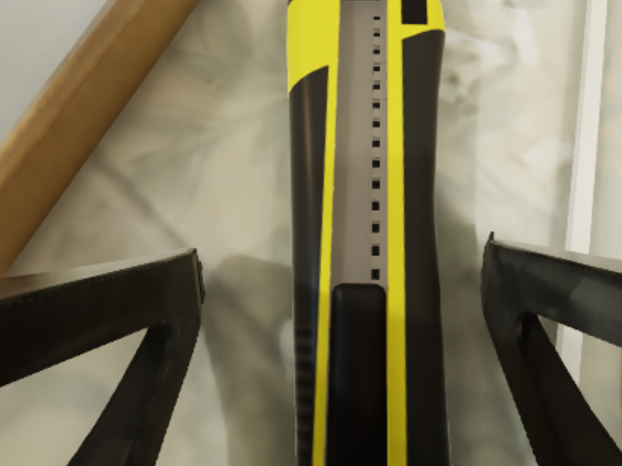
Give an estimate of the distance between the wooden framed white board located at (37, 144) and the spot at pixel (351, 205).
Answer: 6.8 centimeters
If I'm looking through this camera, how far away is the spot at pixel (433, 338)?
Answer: 7.6 centimeters
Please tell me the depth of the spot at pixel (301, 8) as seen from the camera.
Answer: 9.5 centimeters
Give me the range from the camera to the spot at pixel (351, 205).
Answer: 8.5 centimeters
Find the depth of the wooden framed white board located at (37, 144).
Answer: 9.3 centimeters
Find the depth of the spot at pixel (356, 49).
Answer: 9.5 centimeters
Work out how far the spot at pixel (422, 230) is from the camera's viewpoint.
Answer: 8.0 centimeters
